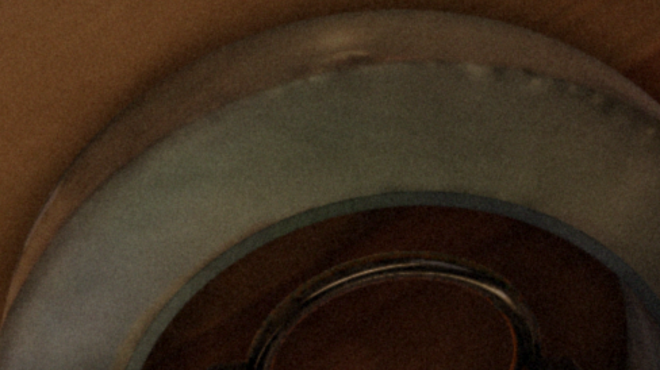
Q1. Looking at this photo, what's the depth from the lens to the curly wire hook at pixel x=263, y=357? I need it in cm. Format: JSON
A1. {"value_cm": 15.9}

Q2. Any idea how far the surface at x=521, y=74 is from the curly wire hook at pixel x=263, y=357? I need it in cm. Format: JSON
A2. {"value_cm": 4.6}

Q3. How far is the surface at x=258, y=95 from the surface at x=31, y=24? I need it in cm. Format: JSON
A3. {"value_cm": 3.9}

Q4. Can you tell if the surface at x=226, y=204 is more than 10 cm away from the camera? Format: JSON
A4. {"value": true}

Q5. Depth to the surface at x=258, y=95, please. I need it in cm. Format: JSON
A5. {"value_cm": 15.6}

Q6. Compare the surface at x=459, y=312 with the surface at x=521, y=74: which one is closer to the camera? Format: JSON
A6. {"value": "surface at x=521, y=74"}

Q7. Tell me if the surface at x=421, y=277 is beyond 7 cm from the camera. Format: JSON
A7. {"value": true}

